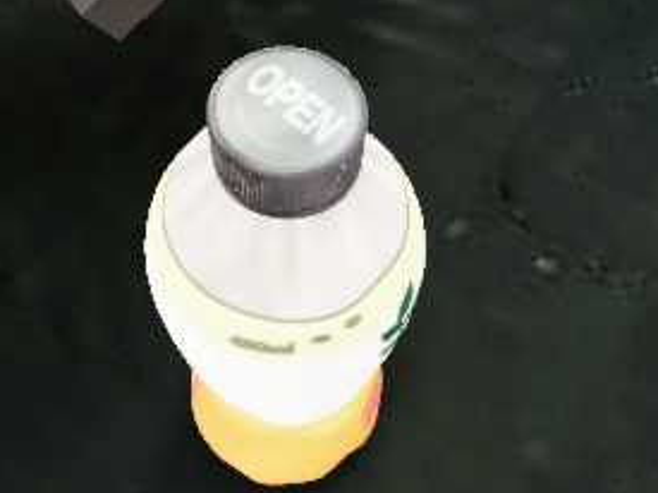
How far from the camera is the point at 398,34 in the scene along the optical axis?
1.357 ft

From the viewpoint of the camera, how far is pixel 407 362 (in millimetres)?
341

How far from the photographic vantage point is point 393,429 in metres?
0.329

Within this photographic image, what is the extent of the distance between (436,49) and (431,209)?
0.286 feet

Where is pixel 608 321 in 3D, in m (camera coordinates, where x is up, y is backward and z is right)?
(-0.031, -0.352, 0.116)

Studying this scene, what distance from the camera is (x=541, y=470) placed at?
324 mm

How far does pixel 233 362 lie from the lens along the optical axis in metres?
0.198

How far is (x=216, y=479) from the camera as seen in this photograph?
318 mm

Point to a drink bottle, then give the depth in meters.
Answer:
(221, 288), 0.183 meters

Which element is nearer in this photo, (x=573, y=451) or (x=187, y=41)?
(x=573, y=451)

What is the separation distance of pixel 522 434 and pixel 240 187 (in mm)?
206

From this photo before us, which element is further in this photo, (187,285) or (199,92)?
(199,92)

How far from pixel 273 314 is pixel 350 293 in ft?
0.055

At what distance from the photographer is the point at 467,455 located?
1.068 ft

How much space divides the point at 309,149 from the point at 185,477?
195 millimetres

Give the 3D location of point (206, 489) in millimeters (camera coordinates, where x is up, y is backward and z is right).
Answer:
(-88, -317, -44)

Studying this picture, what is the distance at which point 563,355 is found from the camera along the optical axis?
34.5 cm

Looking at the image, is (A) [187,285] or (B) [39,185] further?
(B) [39,185]
